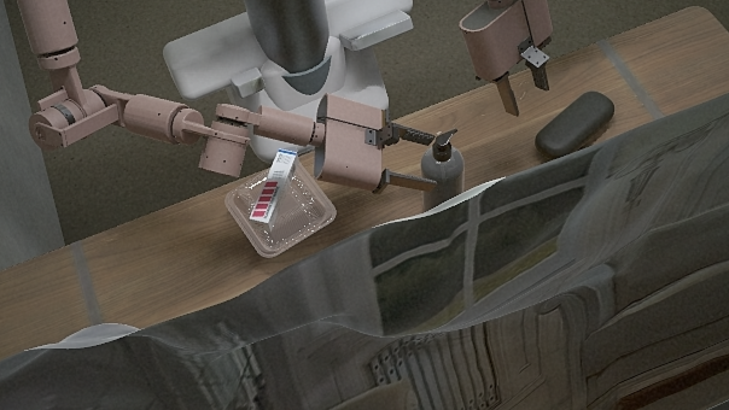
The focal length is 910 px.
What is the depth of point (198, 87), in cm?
184.1
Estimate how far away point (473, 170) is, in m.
1.601
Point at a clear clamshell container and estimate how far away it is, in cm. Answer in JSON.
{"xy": [298, 212], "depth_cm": 151.0}
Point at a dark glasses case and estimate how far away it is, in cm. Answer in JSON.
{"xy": [584, 127], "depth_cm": 157.7}
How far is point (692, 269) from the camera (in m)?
1.001
